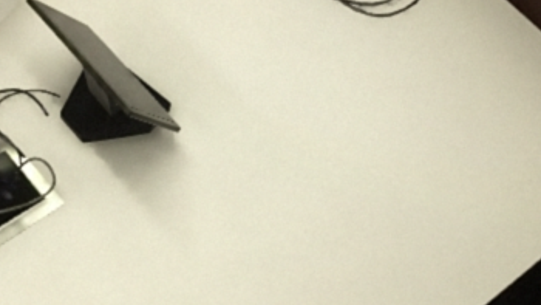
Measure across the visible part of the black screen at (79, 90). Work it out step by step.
Physical span ≈ 12.8 cm
Edges: (60, 111), (114, 53)
Apparent span = √((114 − 60)² + (111 − 53)²) = 79 px
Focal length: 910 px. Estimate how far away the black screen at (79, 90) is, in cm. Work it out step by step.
Depth = focal length × physical span ÷ apparent span = 910 × 12.8 ÷ 79 = 147.4 cm
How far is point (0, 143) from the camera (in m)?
1.438
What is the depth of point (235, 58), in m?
1.591
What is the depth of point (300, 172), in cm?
149.7
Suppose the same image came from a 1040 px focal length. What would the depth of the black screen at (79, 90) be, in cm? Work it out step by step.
Depth = focal length × physical span ÷ apparent span = 1040 × 12.8 ÷ 79 = 168.5 cm
